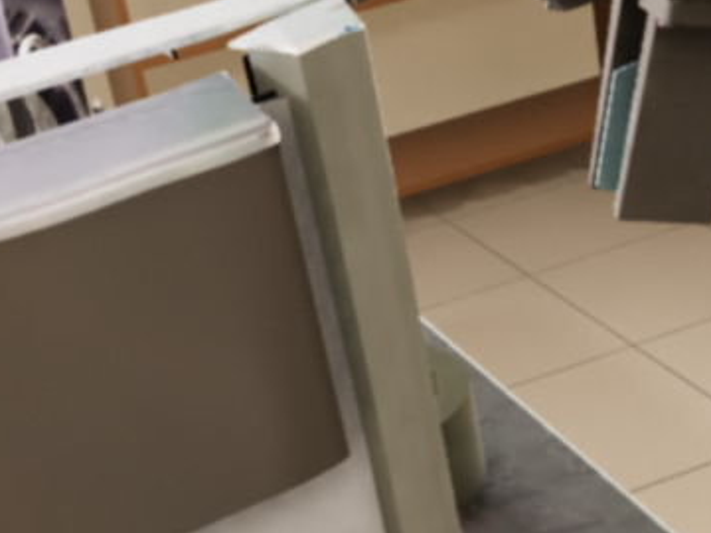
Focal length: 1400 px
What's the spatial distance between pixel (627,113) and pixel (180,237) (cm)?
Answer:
About 19.2 centimeters
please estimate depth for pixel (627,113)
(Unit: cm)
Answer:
About 45.4 centimeters
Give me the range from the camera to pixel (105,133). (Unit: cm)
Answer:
About 31.9 centimeters
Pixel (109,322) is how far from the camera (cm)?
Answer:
About 31.3 centimeters
